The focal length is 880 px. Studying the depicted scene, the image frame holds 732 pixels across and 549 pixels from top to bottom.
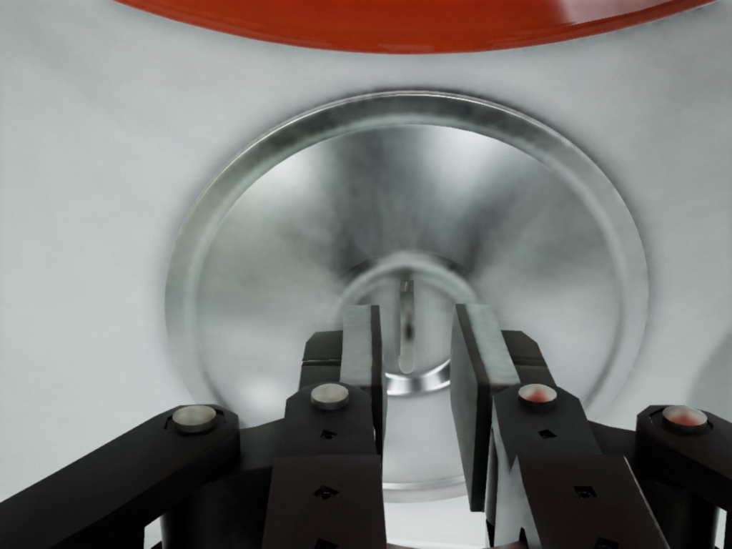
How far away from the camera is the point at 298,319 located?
0.179 meters

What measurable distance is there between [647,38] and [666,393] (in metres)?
0.081

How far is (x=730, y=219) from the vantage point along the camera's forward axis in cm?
17.6

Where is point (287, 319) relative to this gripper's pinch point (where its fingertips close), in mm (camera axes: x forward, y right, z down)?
(12, -25, -6)

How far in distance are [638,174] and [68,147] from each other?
11.0 cm

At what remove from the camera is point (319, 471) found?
0.095 m

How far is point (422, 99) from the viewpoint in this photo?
0.158 metres

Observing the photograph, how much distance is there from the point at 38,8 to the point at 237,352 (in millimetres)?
77

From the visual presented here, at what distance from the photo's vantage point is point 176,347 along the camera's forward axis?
185 millimetres

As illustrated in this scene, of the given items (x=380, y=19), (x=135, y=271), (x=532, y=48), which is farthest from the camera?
(x=135, y=271)

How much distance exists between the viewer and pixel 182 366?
0.187m

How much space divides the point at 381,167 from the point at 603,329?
6.0 centimetres

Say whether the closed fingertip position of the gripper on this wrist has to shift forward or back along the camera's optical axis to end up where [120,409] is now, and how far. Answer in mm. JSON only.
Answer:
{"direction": "forward", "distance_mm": 31}

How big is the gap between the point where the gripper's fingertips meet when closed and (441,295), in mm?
17

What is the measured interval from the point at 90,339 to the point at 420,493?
0.083 metres

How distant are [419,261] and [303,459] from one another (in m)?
0.080

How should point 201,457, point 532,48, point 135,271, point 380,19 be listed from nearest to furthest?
point 201,457 → point 380,19 → point 532,48 → point 135,271

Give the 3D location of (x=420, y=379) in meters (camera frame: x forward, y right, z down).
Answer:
(0.188, 0.012, 0.022)

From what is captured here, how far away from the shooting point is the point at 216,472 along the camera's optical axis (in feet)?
0.370

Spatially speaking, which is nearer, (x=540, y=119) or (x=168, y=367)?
(x=540, y=119)

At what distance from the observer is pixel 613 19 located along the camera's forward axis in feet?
0.431

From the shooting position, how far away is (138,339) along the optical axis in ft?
0.621

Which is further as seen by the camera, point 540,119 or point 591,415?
point 591,415

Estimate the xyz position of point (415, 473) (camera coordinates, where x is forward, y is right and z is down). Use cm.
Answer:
(20.3, 1.1, 4.6)

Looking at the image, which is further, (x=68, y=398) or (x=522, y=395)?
(x=68, y=398)

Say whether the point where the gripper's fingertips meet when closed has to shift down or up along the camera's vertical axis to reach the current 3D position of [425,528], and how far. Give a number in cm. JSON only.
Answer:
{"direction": "down", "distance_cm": 4.8}

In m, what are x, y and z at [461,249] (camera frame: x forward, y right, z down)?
(0.171, 0.019, -0.005)
